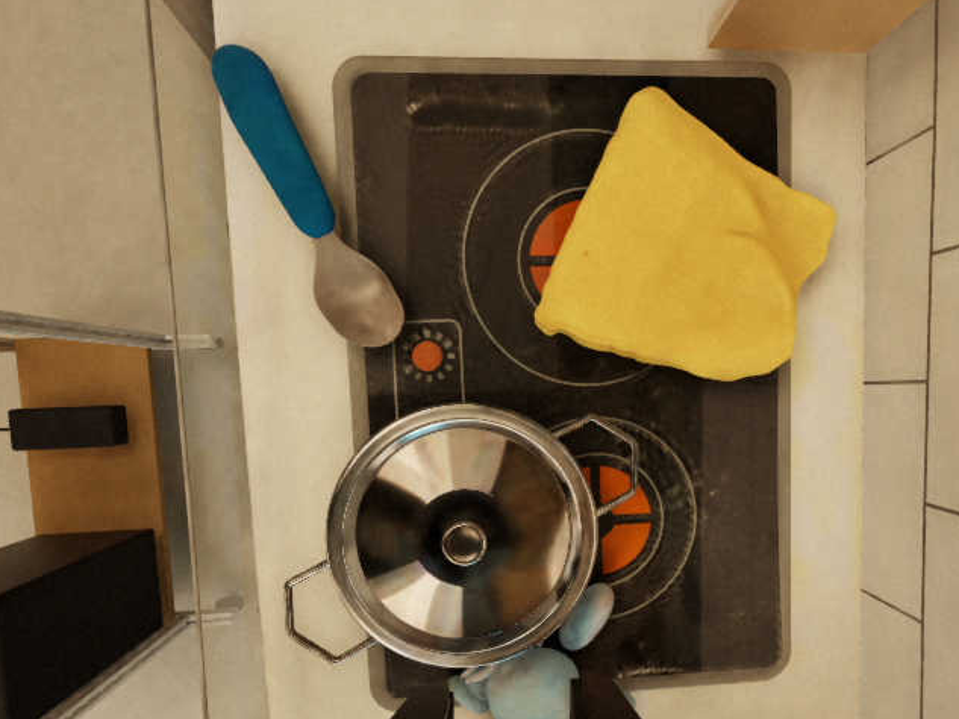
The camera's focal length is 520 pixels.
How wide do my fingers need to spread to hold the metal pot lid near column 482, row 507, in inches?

It measures about 3.3 inches.

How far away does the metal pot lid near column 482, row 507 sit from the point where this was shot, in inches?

Roughly 7.7 inches.

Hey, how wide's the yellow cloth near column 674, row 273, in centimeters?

The yellow cloth near column 674, row 273: about 9.4 centimeters.

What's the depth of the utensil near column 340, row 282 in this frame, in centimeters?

Maybe 21.1 centimeters.

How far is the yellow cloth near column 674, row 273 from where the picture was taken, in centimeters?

The depth is 20.9 centimeters.

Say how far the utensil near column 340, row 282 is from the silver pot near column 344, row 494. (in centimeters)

It comes to 8.7 centimeters.

